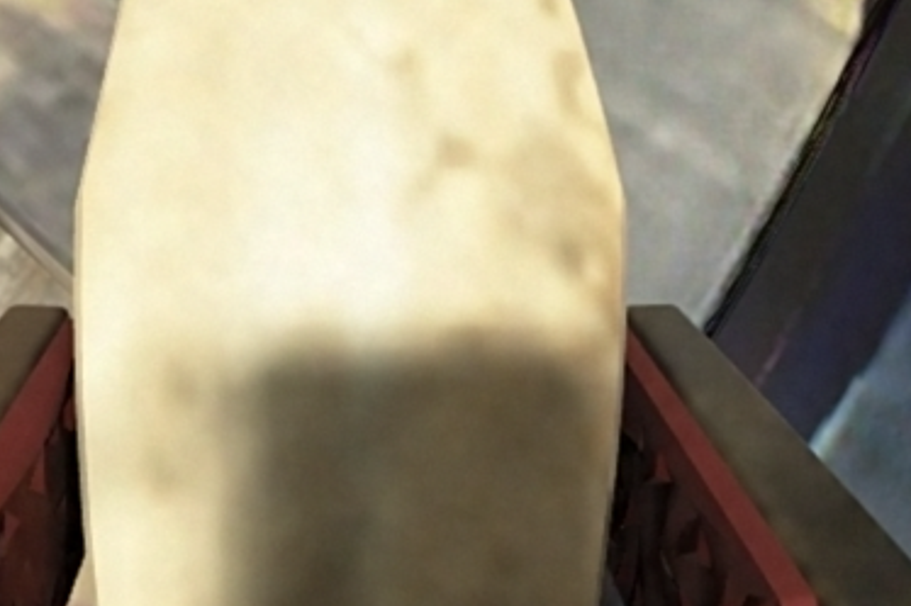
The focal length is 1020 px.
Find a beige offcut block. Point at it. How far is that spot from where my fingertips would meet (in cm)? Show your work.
Where the fingertips would meet: pixel (344, 410), depth ~ 8.3 cm
Beige offcut block: pixel (332, 256), depth ~ 7.1 cm
Forward = object depth - fingertip depth = 7.1 - 8.3 = -1.2 cm
Right of the fingertips ~ -0.1 cm
Down from the fingertips ~ -1.4 cm
Distance = sqrt(forward**2 + right**2 + down**2) = sqrt((-1.2)**2 + (-0.1)**2 + (-1.4)**2) = 1.8 cm
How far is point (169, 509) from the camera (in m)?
0.063
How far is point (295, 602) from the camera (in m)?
0.060
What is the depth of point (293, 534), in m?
0.062
